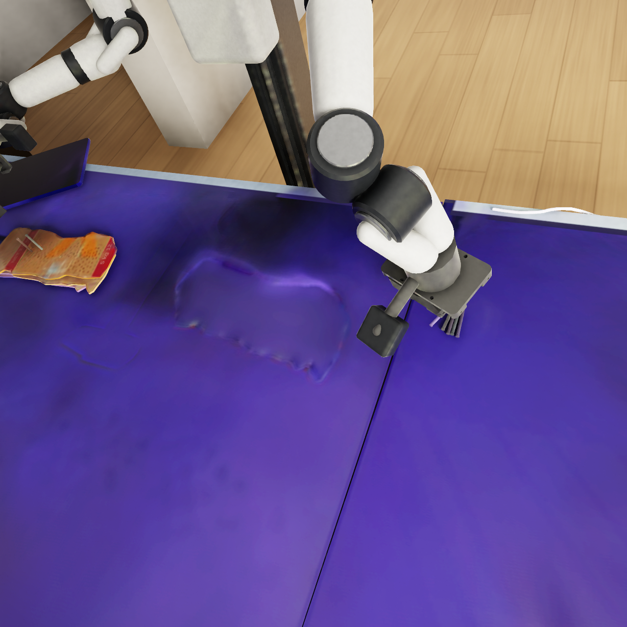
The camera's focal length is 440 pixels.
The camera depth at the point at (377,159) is 14.1 inches.
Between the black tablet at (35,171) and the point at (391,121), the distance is 60.7 inches.
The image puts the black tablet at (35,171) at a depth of 38.9 inches.
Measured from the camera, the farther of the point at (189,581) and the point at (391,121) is the point at (391,121).
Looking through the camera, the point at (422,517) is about 18.0 inches away.
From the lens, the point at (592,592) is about 15.5 inches away.
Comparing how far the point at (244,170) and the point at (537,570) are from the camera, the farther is the point at (244,170).
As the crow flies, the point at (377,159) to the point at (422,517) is 14.0 inches.
